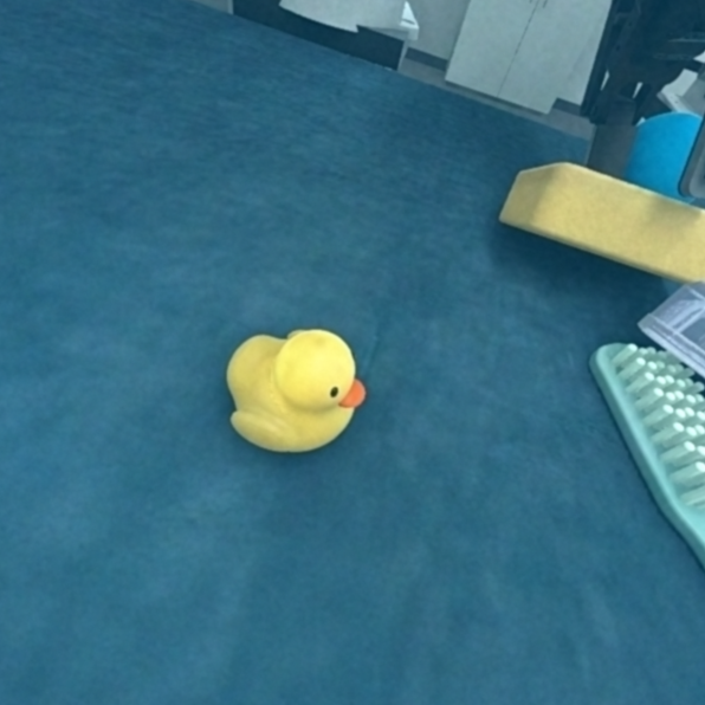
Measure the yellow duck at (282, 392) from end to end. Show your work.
Real size ≈ 3.4 cm
Edge pixels: (234, 399), (360, 382)
Size in the image = √((360 - 234)² + (399 - 382)²) = 127 px
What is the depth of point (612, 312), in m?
0.189
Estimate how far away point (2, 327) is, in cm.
11.1
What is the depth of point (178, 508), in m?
0.092
